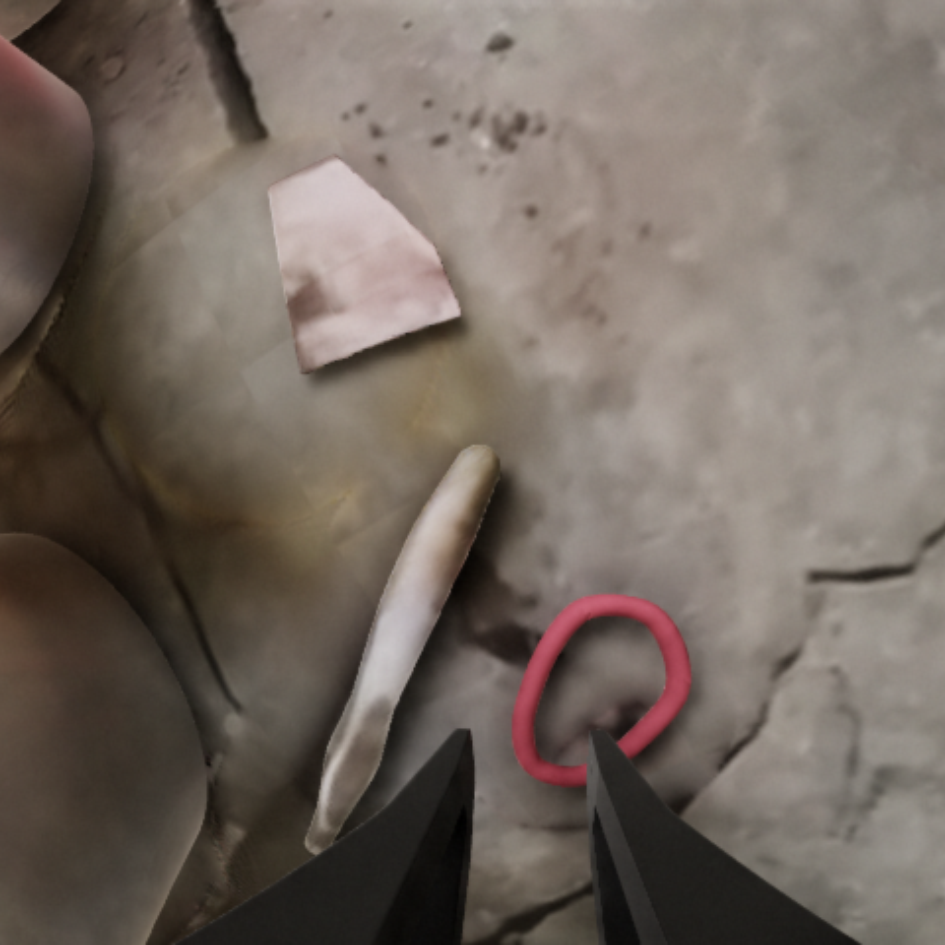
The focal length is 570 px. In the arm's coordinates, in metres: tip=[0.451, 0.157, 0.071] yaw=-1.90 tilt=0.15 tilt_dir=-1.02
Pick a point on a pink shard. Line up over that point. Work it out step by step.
Pink shard: at (388, 294)
Where the gripper would land: (523, 702)
Gap right in the image ≈ -0.028 m
Gap up in the image ≈ 0.087 m
Image right, in the arm's axes = (cos(yaw), sin(yaw)) = (cos(-1.90), sin(-1.90)) = (-0.323, -0.946)
Image up, in the arm's axes = (-sin(yaw), cos(yaw)) = (0.946, -0.323)
Move = gap right · image right + gap up · image up = -0.028 · (-0.323, -0.946) + 0.087 · (0.946, -0.323) = (0.091, -0.002) m
Target = tip + move = (0.451, 0.157) + (0.091, -0.002) = (0.542, 0.155) m
Length of the move = √(0.091² + (-0.002)²) = 0.091 m
Lined up before moving (within 0.02 m)? 0.091 ≥ 0.02, so no
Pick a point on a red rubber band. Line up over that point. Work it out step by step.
Red rubber band: at (524, 751)
Where the gripper would land: (523, 702)
Gap right in the image ≈ 0.000 m
Gap up in the image ≈ -0.013 m
Image right, in the arm's axes = (cos(yaw), sin(yaw)) = (cos(-1.90), sin(-1.90)) = (-0.323, -0.946)
Image up, in the arm's axes = (-sin(yaw), cos(yaw)) = (0.946, -0.323)
Move = gap right · image right + gap up · image up = 0.000 · (-0.323, -0.946) + (-0.013) · (0.946, -0.323) = (-0.012, 0.004) m
Target = tip + move = (0.451, 0.157) + (-0.012, 0.004) = (0.439, 0.161) m
Length of the move = √((-0.012)² + 0.004²) = 0.013 m
Lined up before moving (within 0.02 m)? 0.013 < 0.02, so yes
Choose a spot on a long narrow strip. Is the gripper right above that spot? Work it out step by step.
Long narrow strip: at (394, 627)
Where the gripper would land: (523, 702)
Gap right in the image ≈ -0.027 m
Gap up in the image ≈ 0.019 m
Image right, in the arm's axes = (cos(yaw), sin(yaw)) = (cos(-1.90), sin(-1.90)) = (-0.323, -0.946)
Image up, in the arm's axes = (-sin(yaw), cos(yaw)) = (0.946, -0.323)
Move = gap right · image right + gap up · image up = -0.027 · (-0.323, -0.946) + 0.019 · (0.946, -0.323) = (0.027, 0.019) m
Target = tip + move = (0.451, 0.157) + (0.027, 0.019) = (0.478, 0.176) m
Length of the move = √(0.027² + 0.019²) = 0.033 m
Lined up (within 0.02 m)? 0.033 ≥ 0.02, so no
